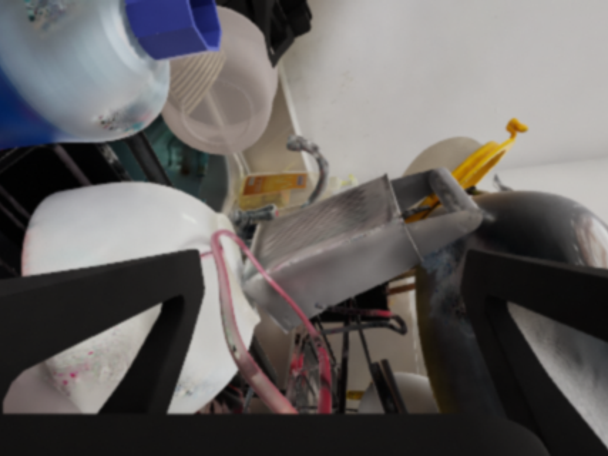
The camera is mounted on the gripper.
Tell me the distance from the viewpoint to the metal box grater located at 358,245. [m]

0.230m

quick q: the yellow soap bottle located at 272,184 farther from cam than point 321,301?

yep

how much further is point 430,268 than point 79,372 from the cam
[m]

0.070m

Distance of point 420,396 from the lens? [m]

0.269m

